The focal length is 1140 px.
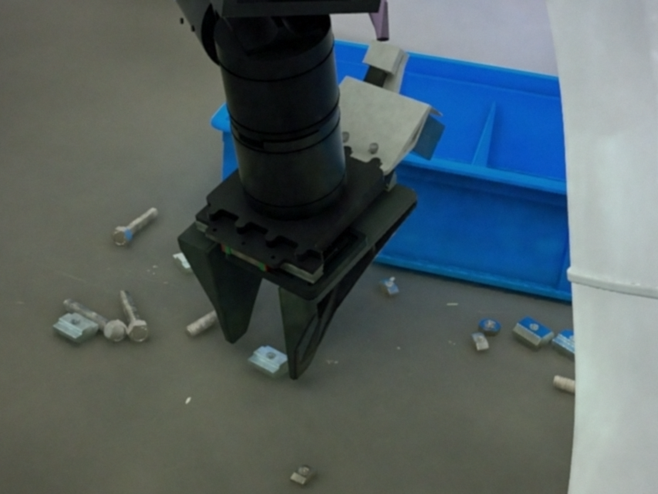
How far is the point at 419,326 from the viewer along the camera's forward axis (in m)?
0.722

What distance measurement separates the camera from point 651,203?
28.0cm

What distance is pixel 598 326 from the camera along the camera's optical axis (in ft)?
1.001

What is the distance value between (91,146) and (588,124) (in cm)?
66.3

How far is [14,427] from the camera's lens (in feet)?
1.987

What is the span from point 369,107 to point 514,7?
1.520 feet

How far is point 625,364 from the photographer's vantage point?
29.5 cm

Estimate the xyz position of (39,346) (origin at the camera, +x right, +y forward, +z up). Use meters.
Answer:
(-0.171, 0.670, -0.058)

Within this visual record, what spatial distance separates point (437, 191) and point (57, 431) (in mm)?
294

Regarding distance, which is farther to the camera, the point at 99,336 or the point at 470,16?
the point at 470,16

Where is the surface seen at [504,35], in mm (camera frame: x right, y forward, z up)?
(167, 1081, 201)

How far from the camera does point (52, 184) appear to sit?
2.773 ft

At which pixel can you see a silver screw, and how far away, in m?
(117,331), 0.675 m

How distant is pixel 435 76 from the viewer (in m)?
0.902

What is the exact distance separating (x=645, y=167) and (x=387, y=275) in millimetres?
495

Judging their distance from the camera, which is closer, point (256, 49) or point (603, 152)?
point (603, 152)

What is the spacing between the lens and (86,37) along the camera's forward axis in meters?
1.115

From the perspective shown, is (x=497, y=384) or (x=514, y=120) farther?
(x=514, y=120)
